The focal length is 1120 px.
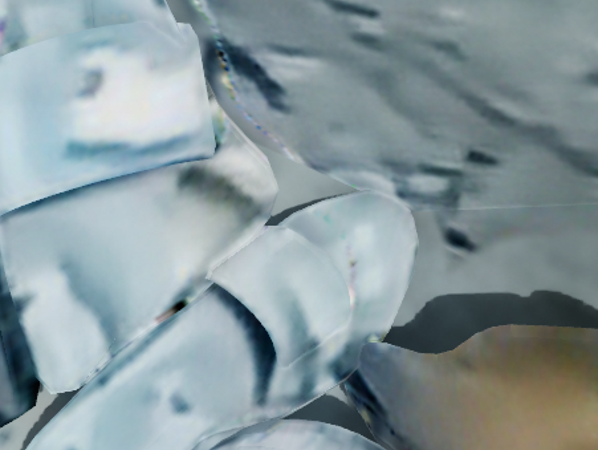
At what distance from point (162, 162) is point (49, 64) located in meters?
0.06

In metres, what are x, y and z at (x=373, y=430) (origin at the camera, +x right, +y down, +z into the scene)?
(0.029, 0.081, 0.462)

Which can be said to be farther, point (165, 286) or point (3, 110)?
point (165, 286)

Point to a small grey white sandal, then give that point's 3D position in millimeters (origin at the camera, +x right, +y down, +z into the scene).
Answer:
[261,355], at (-15, 52, 461)

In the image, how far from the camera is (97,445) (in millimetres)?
438

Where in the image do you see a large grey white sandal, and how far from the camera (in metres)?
(84, 97), 0.391 metres

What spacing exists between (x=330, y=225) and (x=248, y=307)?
0.06 m

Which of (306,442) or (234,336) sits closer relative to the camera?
(306,442)

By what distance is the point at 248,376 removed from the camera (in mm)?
457

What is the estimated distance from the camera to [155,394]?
44.8 cm

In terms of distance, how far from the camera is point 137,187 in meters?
0.45

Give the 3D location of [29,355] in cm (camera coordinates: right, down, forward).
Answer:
(-10.9, 5.3, 45.3)

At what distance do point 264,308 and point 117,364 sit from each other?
63mm

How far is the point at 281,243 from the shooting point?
45.4 centimetres

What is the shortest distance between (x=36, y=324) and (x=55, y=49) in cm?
12.2

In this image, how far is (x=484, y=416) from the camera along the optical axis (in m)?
0.42

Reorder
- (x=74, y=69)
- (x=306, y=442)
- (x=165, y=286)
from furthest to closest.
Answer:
(x=165, y=286)
(x=306, y=442)
(x=74, y=69)

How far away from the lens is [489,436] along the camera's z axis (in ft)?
1.38

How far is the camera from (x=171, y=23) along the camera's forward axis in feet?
1.33
